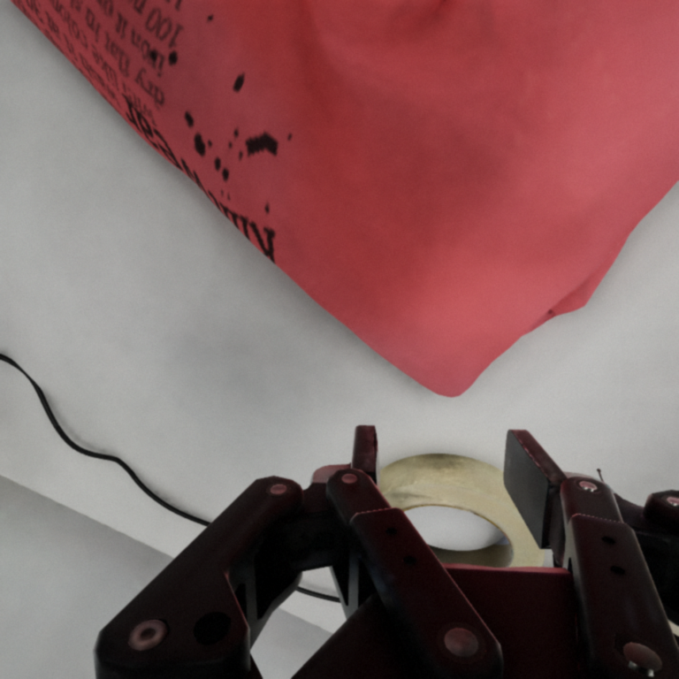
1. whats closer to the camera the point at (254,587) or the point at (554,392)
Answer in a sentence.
Weighing the point at (254,587) against the point at (554,392) for camera distance, the nearer is the point at (254,587).
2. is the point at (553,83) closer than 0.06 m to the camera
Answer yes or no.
no
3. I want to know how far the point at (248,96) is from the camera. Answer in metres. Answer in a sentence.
The estimated depth of the point at (248,96) from the camera is 0.167 m.
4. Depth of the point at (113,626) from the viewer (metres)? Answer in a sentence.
The point at (113,626) has a depth from the camera of 0.075 m.
